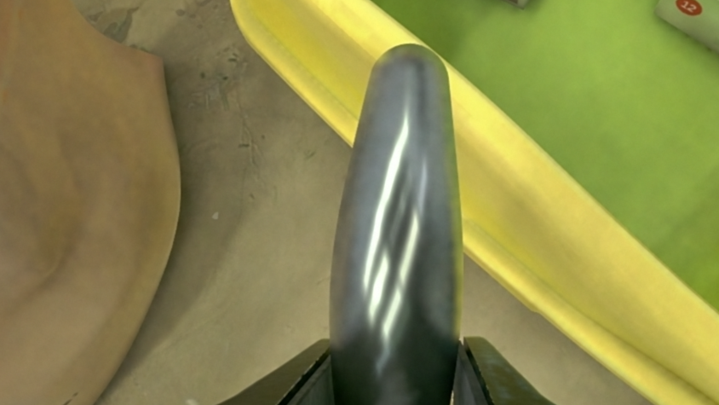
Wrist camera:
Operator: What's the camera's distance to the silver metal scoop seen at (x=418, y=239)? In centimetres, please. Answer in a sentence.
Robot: The silver metal scoop seen at (x=418, y=239) sits 7.4 cm from the camera.
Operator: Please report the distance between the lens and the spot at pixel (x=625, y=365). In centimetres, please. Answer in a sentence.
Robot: Along the camera's viewing axis, the spot at pixel (x=625, y=365) is 20.2 cm out.
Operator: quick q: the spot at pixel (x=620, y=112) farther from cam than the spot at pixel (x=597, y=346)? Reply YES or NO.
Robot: YES
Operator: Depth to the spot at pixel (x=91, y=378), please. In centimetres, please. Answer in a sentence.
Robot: The depth at the spot at pixel (x=91, y=378) is 30.8 cm.
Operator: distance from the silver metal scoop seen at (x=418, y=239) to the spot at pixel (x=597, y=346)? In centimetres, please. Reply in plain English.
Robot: Straight-line distance, the silver metal scoop seen at (x=418, y=239) to the spot at pixel (x=597, y=346): 16.5 cm.
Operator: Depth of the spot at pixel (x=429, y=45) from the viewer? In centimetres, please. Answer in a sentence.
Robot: Measured from the camera, the spot at pixel (x=429, y=45) is 33.0 cm away.
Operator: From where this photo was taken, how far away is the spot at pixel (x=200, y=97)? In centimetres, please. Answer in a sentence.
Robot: The distance from the camera to the spot at pixel (x=200, y=97) is 36.1 cm.
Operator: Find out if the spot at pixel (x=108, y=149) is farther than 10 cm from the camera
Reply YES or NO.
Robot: YES
